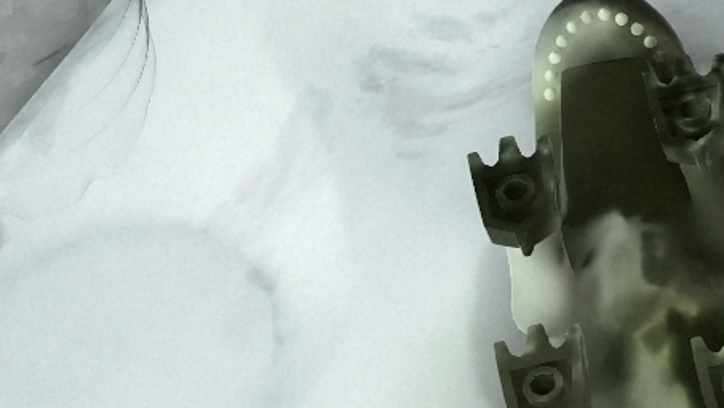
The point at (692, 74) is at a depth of 56.1 cm.
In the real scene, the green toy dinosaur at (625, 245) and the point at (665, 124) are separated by 2.3 cm, point to point.
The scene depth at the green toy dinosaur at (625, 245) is 56.4 cm.
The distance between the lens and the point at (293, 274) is 62.6 cm.
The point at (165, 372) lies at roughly 61.7 cm from the camera.
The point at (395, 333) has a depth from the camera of 60.9 cm.
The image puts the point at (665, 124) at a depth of 55.6 cm.
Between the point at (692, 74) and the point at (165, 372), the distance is 12.1 cm.
